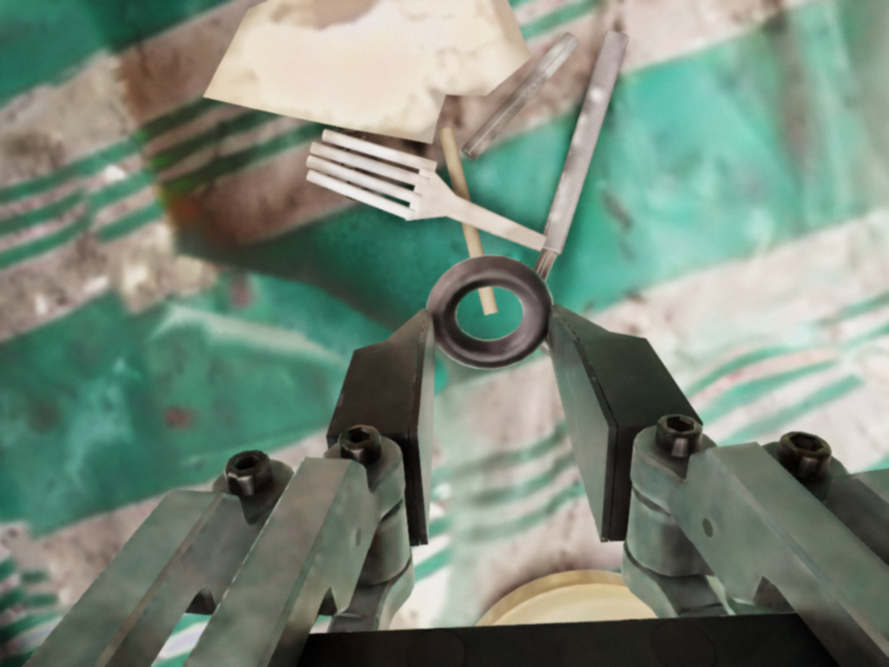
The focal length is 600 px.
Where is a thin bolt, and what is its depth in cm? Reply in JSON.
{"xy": [483, 141], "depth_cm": 22.4}
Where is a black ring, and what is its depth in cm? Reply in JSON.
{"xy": [440, 299], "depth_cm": 13.0}
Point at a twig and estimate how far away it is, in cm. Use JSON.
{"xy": [457, 175], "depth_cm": 22.6}
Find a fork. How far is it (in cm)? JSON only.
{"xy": [430, 203], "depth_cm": 21.9}
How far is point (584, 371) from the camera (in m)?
0.095
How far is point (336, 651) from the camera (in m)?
0.050
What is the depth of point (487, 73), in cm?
22.4
